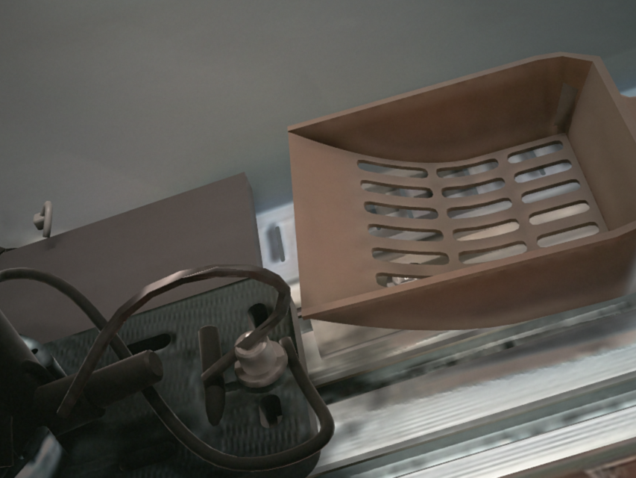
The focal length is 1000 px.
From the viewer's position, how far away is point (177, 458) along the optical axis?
0.257m

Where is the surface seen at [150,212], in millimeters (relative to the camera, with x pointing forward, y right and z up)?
(354, -59, 9)

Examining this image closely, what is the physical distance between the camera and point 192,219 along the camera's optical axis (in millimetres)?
344

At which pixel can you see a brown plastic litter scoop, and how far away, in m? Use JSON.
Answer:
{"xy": [584, 105], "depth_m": 0.314}

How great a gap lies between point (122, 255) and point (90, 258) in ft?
0.042

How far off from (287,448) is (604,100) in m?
0.140

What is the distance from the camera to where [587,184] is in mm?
308

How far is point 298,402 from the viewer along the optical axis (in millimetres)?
259

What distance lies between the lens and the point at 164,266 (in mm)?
330

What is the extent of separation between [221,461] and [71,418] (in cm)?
4.5

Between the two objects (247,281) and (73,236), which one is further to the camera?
(73,236)

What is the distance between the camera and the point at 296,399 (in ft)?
0.852

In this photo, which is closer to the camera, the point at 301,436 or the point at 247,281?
the point at 301,436

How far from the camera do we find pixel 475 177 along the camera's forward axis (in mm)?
326

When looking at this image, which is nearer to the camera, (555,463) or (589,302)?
(555,463)

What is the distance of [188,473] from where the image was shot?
0.253 m

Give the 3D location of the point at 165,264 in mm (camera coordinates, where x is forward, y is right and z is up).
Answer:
(330, -51, -9)

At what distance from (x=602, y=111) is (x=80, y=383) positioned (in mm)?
169
